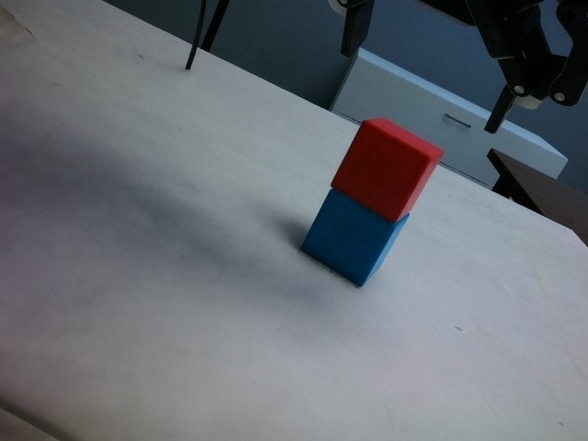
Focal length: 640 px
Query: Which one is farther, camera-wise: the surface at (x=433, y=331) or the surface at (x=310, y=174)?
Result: surface at (x=310, y=174)
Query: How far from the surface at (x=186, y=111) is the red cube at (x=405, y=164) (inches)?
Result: 11.4
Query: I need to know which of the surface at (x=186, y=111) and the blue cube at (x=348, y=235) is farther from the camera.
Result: surface at (x=186, y=111)
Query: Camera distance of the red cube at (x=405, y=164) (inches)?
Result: 15.8
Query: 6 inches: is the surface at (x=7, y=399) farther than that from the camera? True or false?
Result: true
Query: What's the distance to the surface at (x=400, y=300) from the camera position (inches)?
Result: 17.5
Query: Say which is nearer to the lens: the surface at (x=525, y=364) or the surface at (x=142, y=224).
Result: surface at (x=142, y=224)
